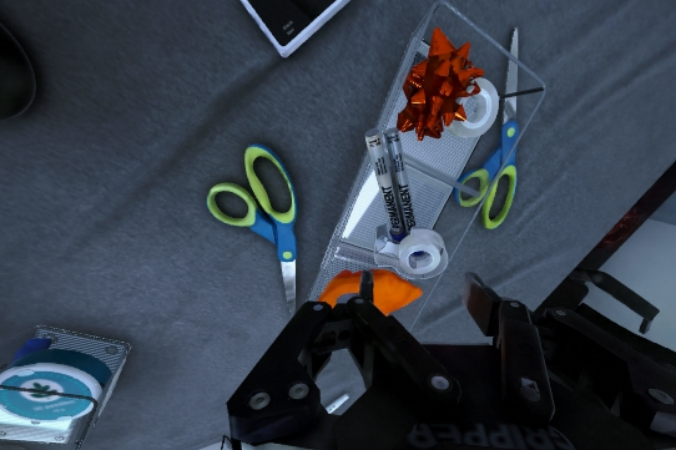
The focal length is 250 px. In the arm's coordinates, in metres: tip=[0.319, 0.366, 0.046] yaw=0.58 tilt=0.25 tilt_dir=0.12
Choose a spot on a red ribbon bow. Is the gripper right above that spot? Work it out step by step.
Red ribbon bow: pixel (445, 66)
Where the gripper would land: (383, 235)
Gap right in the image: about 0.037 m
Gap up in the image: about 0.137 m
Image right, in the arm's axes = (cos(yaw), sin(yaw)) = (cos(0.58), sin(0.58)) = (0.836, 0.548)
Image up, in the arm's axes = (-sin(yaw), cos(yaw)) = (-0.548, 0.836)
Move = gap right * image right + gap up * image up = 0.037 * (0.836, 0.548) + 0.137 * (-0.548, 0.836) = (-0.044, 0.135) m
Target = tip + move = (0.319, 0.366) + (-0.044, 0.135) = (0.275, 0.501) m
Length of the move = sqrt((-0.044)^2 + 0.135^2) = 0.142 m
Lined up (within 0.02 m)? 0.142 >= 0.02, so no
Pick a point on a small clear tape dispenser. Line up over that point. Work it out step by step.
Small clear tape dispenser: pixel (410, 264)
Where the gripper would land: (383, 235)
Gap right in the image: about 0.035 m
Gap up in the image: about -0.038 m
Image right, in the arm's axes = (cos(yaw), sin(yaw)) = (cos(0.58), sin(0.58)) = (0.836, 0.548)
Image up, in the arm's axes = (-sin(yaw), cos(yaw)) = (-0.548, 0.836)
Move = gap right * image right + gap up * image up = 0.035 * (0.836, 0.548) + (-0.038) * (-0.548, 0.836) = (0.050, -0.013) m
Target = tip + move = (0.319, 0.366) + (0.050, -0.013) = (0.369, 0.353) m
Length of the move = sqrt(0.050^2 + (-0.013)^2) = 0.052 m
Lined up already (within 0.02 m)? 0.052 >= 0.02, so no
